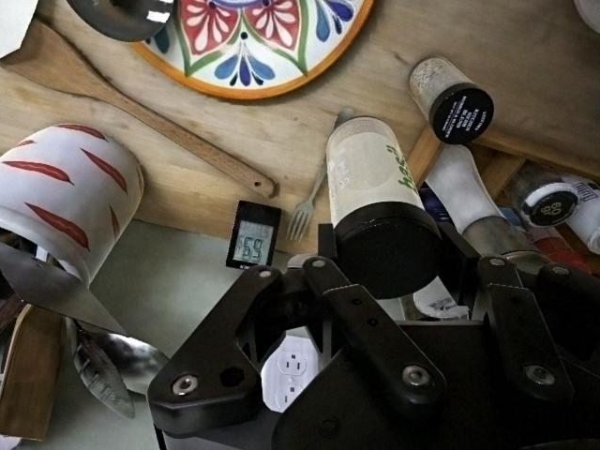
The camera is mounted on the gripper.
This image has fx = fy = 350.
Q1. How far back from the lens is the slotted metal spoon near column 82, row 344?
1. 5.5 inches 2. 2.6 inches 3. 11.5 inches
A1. 3.

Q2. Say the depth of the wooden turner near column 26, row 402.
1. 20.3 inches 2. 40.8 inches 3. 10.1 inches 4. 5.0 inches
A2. 3.

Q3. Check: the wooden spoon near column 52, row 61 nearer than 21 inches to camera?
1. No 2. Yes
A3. 2.

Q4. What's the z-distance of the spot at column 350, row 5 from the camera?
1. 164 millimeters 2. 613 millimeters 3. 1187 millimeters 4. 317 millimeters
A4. 4.

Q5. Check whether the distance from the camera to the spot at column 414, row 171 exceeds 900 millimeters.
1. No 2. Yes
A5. 1.

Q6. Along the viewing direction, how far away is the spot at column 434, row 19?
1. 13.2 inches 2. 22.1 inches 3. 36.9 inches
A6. 1.

